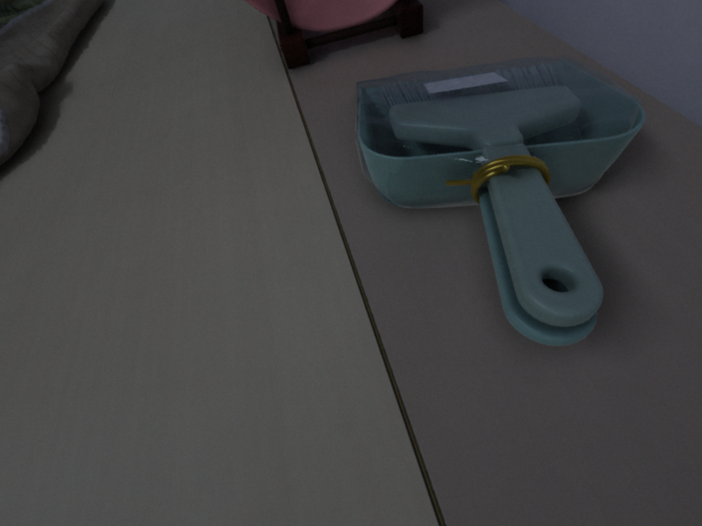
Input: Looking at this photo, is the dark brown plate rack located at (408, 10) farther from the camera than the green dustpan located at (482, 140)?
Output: yes
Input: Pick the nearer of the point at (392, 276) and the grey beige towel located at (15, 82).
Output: the point at (392, 276)
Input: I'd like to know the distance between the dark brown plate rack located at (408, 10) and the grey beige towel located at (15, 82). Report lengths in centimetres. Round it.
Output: 35 cm
